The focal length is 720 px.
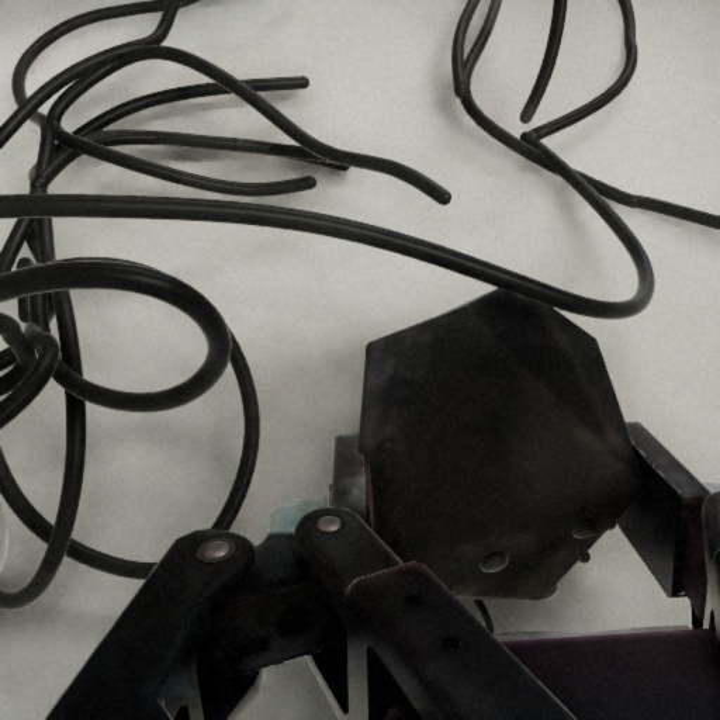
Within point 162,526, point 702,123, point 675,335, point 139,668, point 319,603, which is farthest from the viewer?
point 702,123

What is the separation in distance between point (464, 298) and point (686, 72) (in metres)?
0.124

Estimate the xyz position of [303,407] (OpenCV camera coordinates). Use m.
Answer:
(-0.016, 0.013, 0.196)

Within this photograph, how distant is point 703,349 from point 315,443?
0.113m

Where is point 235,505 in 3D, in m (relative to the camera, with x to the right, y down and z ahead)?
(-0.030, 0.035, 0.173)

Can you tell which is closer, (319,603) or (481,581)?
(319,603)

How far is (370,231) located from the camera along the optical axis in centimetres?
13.6

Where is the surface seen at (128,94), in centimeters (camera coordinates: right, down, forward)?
(-8.0, -9.2, 24.7)

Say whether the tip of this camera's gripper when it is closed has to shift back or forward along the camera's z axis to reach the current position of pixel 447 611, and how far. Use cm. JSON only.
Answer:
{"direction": "back", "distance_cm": 8.0}

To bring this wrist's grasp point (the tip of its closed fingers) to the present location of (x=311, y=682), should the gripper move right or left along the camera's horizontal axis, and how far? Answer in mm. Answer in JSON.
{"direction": "left", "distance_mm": 40}

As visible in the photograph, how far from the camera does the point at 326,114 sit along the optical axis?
0.796ft

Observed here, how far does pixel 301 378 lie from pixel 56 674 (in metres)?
0.093

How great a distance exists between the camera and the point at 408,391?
15.0 centimetres

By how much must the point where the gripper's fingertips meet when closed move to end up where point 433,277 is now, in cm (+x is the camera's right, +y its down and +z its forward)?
(-0.7, -4.8, 4.3)

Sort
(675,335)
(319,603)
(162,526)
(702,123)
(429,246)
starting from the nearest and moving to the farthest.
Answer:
(319,603), (429,246), (162,526), (675,335), (702,123)

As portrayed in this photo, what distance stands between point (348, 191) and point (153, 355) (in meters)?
0.080

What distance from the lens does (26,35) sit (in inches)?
10.25

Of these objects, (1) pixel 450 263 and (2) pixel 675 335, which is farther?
(2) pixel 675 335

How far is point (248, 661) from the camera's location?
0.116 metres

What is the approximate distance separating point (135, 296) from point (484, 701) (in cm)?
16.6

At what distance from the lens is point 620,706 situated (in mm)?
83

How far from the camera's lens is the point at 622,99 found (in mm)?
245

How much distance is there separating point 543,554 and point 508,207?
0.117m

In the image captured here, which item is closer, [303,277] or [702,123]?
[303,277]

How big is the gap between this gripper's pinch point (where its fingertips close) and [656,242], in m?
0.098

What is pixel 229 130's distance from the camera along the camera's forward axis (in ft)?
0.787

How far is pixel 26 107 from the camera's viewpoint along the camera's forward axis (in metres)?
0.210
